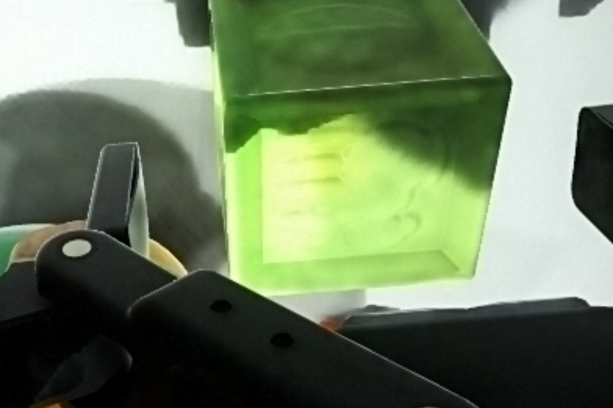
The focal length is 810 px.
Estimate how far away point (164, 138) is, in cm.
22.3
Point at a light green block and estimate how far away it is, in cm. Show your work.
Pixel: (335, 194)
Edge pixels: (215, 138), (506, 114)
Apparent span = √((506 - 215)² + (138 - 114)²) = 292 px
Real span ≈ 5.5 cm
Depth = focal length · real span / apparent span = 810 · 5.5 / 292 = 15.3 cm
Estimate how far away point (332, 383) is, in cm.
7.9
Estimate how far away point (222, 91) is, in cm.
15.4
